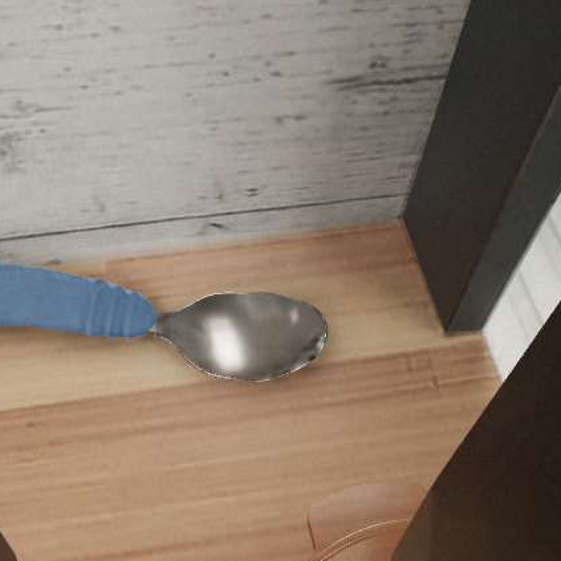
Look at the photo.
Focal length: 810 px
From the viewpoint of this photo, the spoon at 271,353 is 24 cm away.
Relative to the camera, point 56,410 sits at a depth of 23 cm.
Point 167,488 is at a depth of 22 cm.
